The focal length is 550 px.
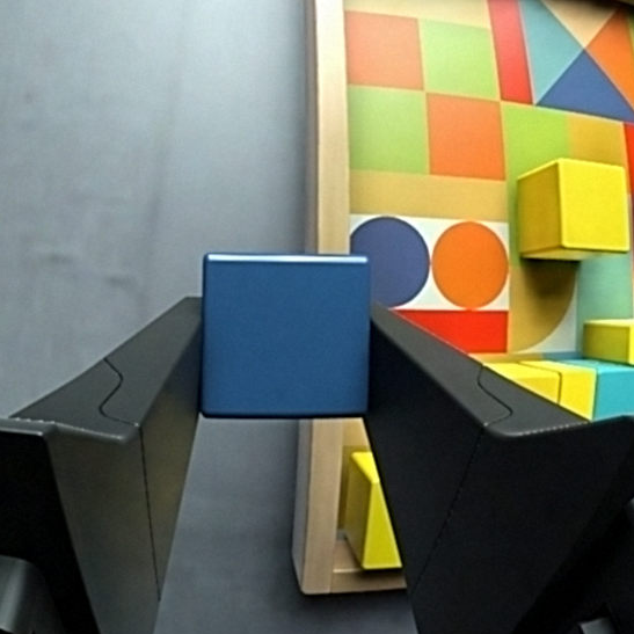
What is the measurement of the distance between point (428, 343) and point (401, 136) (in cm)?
11.3

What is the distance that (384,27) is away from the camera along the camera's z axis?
177mm

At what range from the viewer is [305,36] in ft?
0.572

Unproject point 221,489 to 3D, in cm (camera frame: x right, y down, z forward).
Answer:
(-3.1, 6.0, 17.9)

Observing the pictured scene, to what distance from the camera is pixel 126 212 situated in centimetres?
17.1

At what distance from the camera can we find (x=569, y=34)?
18.9 centimetres

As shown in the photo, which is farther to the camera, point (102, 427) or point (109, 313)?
point (109, 313)

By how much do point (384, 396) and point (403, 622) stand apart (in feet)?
0.489

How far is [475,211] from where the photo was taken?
18.3 cm

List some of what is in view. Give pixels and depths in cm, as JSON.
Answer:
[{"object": "yellow cube", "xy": [591, 223], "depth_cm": 15.9}, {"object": "blue block", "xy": [314, 308], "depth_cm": 9.3}, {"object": "yellow bar", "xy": [617, 340], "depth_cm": 17.0}]

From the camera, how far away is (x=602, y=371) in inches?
6.34

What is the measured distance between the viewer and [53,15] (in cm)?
16.4

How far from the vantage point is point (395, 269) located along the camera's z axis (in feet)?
0.588

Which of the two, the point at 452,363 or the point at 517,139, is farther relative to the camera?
the point at 517,139

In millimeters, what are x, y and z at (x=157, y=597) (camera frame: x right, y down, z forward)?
(-22, 42, 71)

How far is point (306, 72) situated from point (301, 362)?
0.121 metres

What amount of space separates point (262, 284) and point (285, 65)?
4.70 inches

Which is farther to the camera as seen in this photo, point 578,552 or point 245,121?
point 245,121
